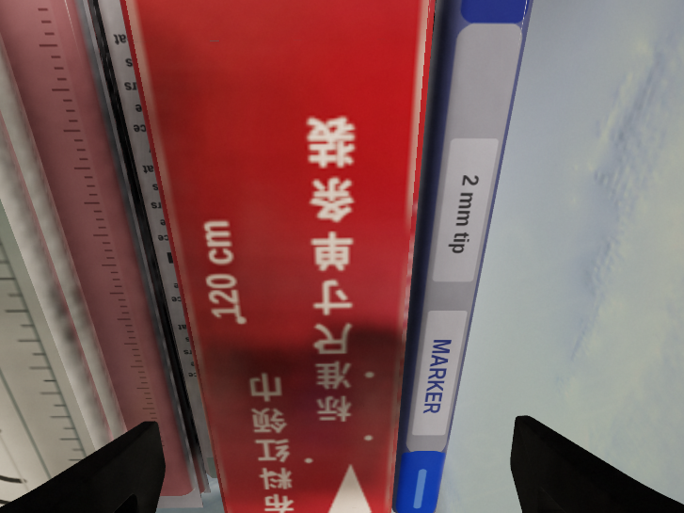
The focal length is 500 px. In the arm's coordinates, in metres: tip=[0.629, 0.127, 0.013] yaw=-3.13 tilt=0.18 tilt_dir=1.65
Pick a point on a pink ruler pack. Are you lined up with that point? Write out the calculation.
Pink ruler pack: pixel (44, 38)
Going straight down, the gripper lands at: (334, 340)
Error right in the image ≈ -0.064 m
Error up in the image ≈ 0.079 m
Image right, in the arm's axes = (cos(yaw), sin(yaw)) = (cos(-3.13), sin(-3.13)) = (-1.000, -0.012)
Image up, in the arm's axes = (-sin(yaw), cos(yaw)) = (0.012, -1.000)
Move = error right × image right + error up × image up = -0.064 × (-1.000, -0.012) + 0.079 × (0.012, -1.000) = (0.065, -0.078) m
Goal = tip + move = (0.629, 0.127) + (0.065, -0.078) = (0.694, 0.049) m
Distance to move = √(0.065² + (-0.078)²) = 0.102 m
Lined up (within 0.02 m)? 0.102 ≥ 0.02, so no
